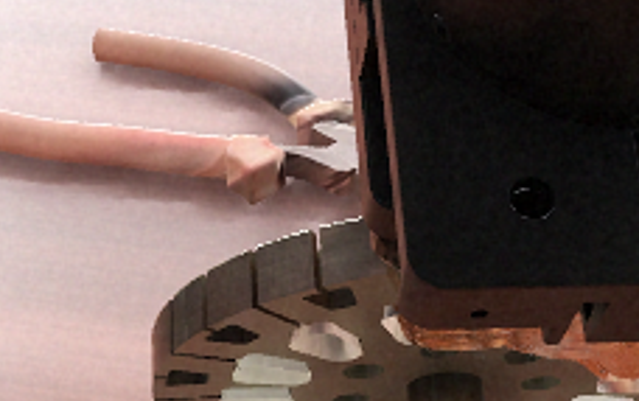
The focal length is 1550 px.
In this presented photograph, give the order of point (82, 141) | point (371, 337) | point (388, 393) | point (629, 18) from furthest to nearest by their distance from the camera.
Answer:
point (82, 141), point (388, 393), point (371, 337), point (629, 18)

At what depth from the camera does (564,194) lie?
194 mm

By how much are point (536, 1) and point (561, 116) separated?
0.85 inches

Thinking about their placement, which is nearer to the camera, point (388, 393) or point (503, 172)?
point (503, 172)

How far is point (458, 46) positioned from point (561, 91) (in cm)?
1.5

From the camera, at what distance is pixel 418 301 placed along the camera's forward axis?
192 millimetres

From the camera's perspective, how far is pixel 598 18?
0.180 m

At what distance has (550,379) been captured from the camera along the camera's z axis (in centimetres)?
34.9

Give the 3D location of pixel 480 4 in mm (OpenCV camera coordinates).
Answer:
(20, -24, 191)

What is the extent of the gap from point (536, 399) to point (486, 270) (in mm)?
173

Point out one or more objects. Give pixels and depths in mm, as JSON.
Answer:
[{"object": "pliers", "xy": [312, 164], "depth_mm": 520}]

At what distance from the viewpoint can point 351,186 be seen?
1.693 ft

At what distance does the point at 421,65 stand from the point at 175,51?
1.297 ft

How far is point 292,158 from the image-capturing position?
523mm

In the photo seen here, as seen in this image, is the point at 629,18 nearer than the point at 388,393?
Yes

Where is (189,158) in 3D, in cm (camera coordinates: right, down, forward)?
(-4.4, -1.4, 52.4)

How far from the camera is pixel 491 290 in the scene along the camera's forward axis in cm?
18.8

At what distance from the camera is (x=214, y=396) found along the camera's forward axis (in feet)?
1.121
